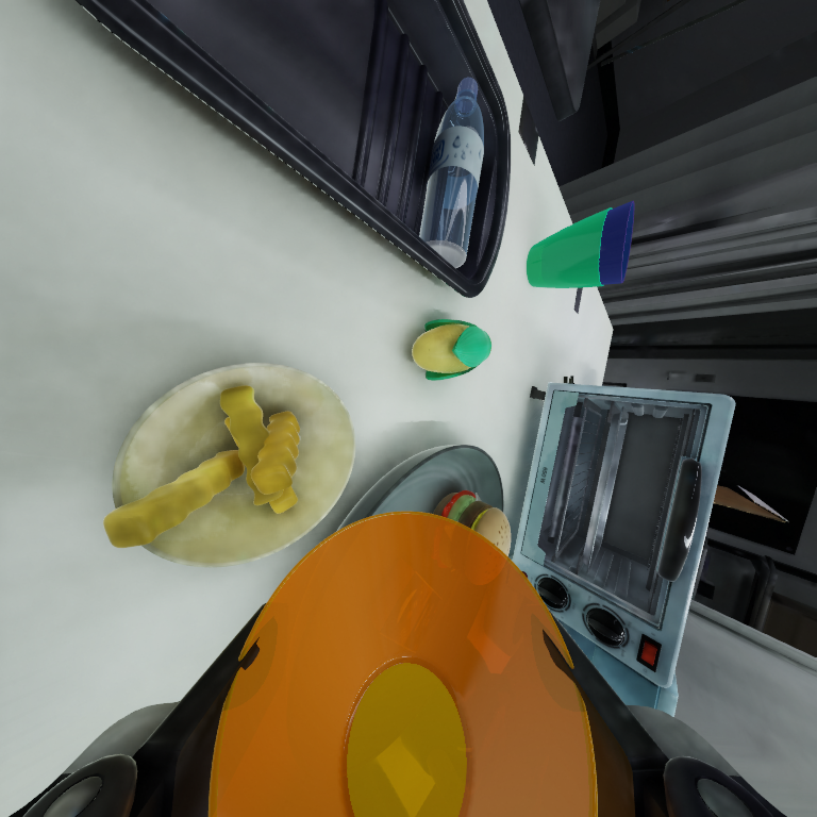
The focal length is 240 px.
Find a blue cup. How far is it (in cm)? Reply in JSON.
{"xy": [612, 232], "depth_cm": 24.6}
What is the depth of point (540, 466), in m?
0.360
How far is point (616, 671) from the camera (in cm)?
28.4
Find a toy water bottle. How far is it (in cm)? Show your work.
Position in the image: (450, 238)
Endpoints: (429, 167), (479, 175)
Size in pixels = sqrt((479 - 429)^2 + (175 - 167)^2) = 51 px
True size ≈ 3.4 cm
Depth = focal length * true size / size in pixels = 240 * 3.4 / 51 = 16.0 cm
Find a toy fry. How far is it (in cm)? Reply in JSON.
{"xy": [196, 482], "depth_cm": 8.7}
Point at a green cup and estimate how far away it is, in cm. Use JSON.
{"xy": [562, 248], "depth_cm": 28.0}
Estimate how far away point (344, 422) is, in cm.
12.6
